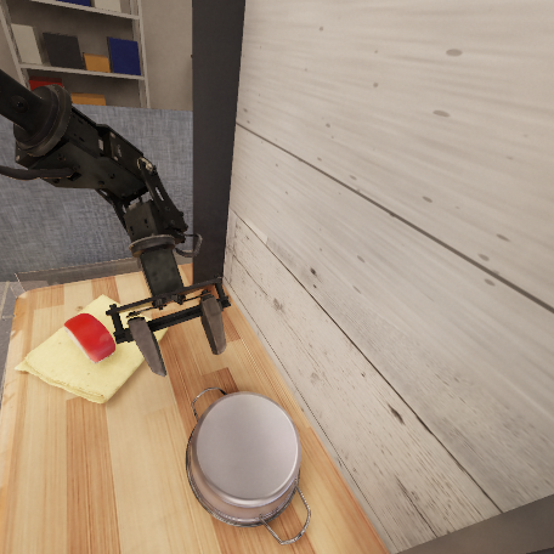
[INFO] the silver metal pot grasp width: 90 mm
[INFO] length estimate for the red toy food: 54 mm
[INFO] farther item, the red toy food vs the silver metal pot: The red toy food
